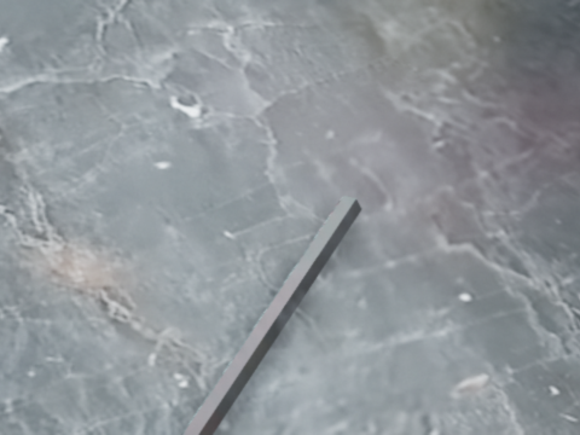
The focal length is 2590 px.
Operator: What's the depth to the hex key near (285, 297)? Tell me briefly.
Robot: Looks like 491 mm.
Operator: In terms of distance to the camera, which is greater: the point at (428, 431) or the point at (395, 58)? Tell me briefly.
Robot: The point at (395, 58), it's more distant.
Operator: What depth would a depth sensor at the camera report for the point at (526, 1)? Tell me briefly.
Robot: Depth: 575 mm.
